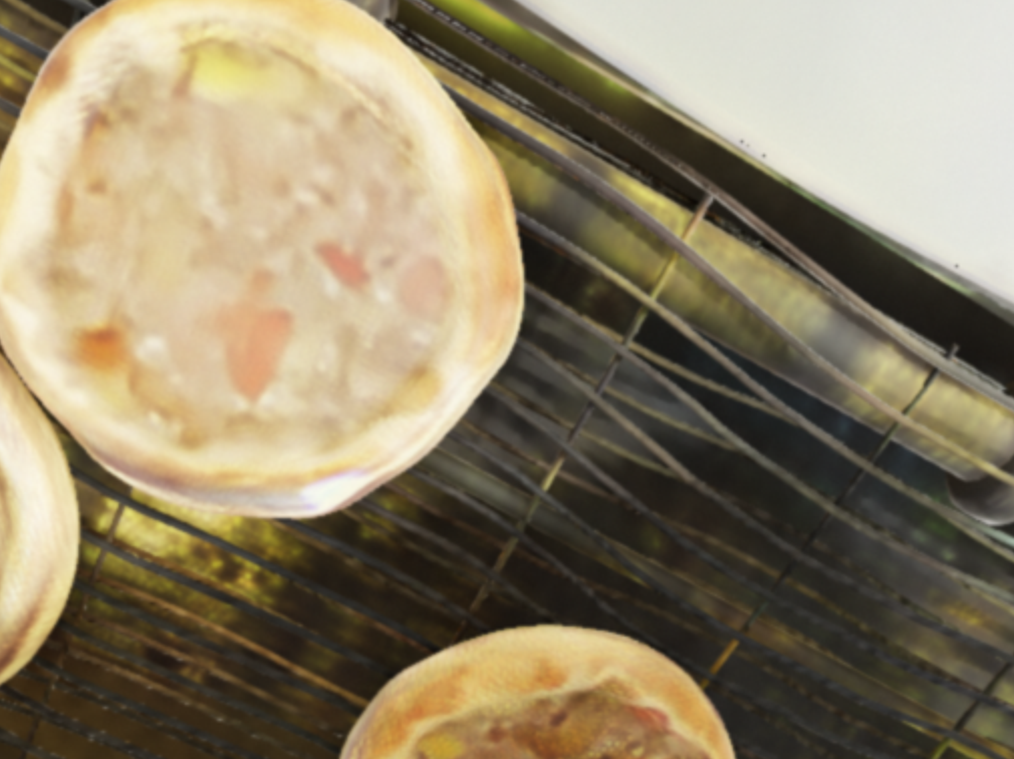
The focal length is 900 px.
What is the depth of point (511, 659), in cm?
20.8
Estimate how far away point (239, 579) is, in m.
0.266
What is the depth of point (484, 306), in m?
0.180
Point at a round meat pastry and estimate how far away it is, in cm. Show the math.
Location: (330, 304)
Opposite edges: (64, 426), (424, 66)
Span in the image = sqrt((424 - 64)**2 + (426 - 66)**2) = 509 px
True span ~ 10.3 cm
Distance = focal length * true span / span in the image = 900 * 10.3 / 509 = 18.2 cm
